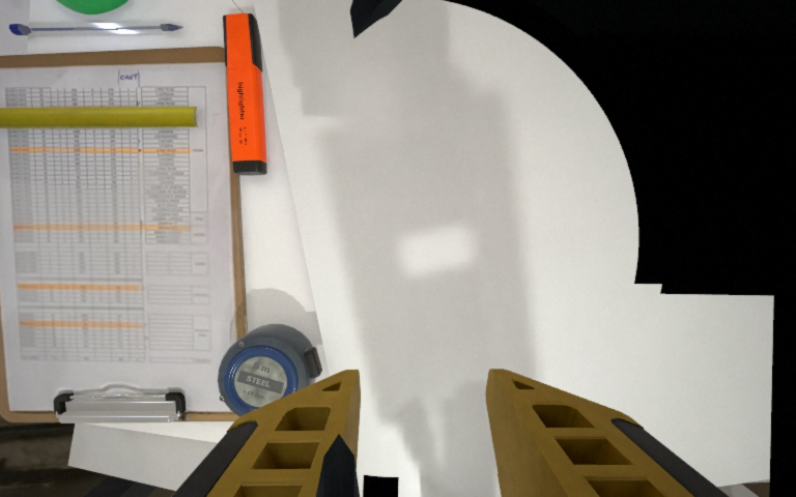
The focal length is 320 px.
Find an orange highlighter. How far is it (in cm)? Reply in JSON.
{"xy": [250, 91], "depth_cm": 24.9}
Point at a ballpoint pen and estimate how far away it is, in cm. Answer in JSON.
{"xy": [47, 27], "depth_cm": 26.0}
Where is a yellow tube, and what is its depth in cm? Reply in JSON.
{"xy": [144, 113], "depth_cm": 26.0}
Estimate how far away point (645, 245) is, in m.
0.014
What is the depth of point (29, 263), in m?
0.276
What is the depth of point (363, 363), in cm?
25.7
